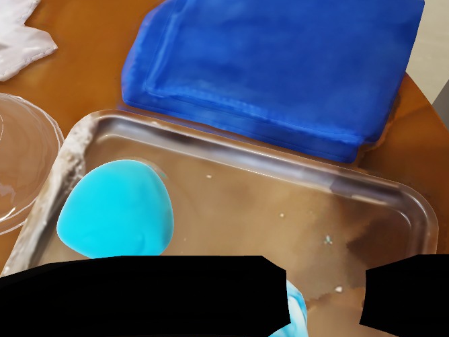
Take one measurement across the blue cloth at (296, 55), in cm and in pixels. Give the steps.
Physical span: about 16.3 cm
Edge pixels: (148, 12), (399, 86)
Apparent span = sqrt((399 - 148)^2 + (86 - 12)^2) = 262 px
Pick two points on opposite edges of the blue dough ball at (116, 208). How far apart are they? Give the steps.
Physical span: about 5.2 cm
Edge pixels: (61, 211), (171, 206)
Apparent span = sqrt((171 - 61)^2 + (211 - 206)^2) = 110 px
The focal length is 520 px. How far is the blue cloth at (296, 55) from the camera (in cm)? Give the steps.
Depth = focal length * physical span / apparent span = 520 * 16.3 / 262 = 32.4 cm
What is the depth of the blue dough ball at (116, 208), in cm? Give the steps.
Depth = focal length * physical span / apparent span = 520 * 5.2 / 110 = 24.6 cm
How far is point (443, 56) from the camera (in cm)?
128.4
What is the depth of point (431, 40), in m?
1.304
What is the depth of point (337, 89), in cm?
30.2
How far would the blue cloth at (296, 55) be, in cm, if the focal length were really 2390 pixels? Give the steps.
Depth = focal length * physical span / apparent span = 2390 * 16.3 / 262 = 148.7 cm
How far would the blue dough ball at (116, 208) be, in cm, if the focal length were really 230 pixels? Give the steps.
Depth = focal length * physical span / apparent span = 230 * 5.2 / 110 = 10.9 cm
